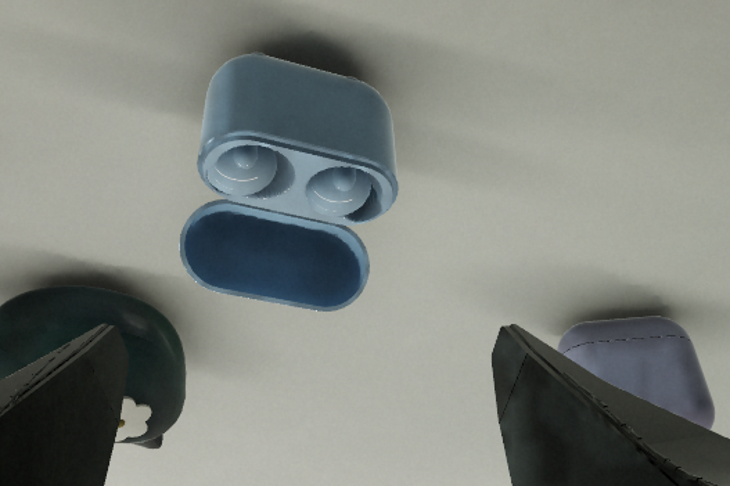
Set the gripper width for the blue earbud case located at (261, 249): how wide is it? Somewhere near 0.045 m.
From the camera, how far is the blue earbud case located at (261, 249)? 0.194 m from the camera.
